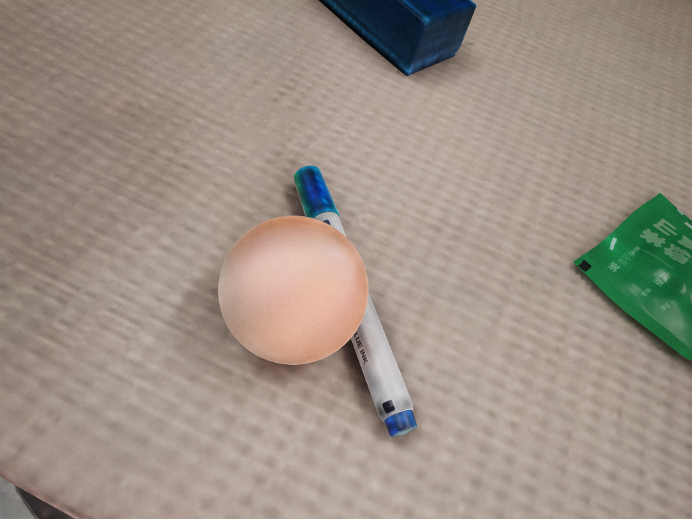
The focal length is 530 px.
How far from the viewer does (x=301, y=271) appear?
19.1 cm

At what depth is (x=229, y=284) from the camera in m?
0.199

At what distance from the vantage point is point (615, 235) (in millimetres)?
307

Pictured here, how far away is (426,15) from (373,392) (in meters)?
0.242

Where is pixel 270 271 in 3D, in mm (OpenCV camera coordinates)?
(-27, 4, 191)

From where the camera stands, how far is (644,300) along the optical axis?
0.282 metres

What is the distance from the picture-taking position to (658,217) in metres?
0.322

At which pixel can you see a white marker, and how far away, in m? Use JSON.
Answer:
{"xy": [401, 417], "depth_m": 0.213}

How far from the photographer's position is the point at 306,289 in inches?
7.47

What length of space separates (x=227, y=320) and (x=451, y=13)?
0.256 metres

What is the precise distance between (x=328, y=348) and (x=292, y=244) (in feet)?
0.140

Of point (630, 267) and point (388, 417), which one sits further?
point (630, 267)

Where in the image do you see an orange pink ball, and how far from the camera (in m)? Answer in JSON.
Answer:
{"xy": [276, 309], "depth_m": 0.189}

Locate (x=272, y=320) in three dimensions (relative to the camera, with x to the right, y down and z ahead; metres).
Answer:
(-0.027, 0.022, 0.191)

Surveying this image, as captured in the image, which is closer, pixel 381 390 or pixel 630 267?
pixel 381 390

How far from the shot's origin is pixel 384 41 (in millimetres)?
361

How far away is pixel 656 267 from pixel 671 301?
22 mm

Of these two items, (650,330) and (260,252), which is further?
(650,330)

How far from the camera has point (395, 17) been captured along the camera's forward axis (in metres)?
0.344
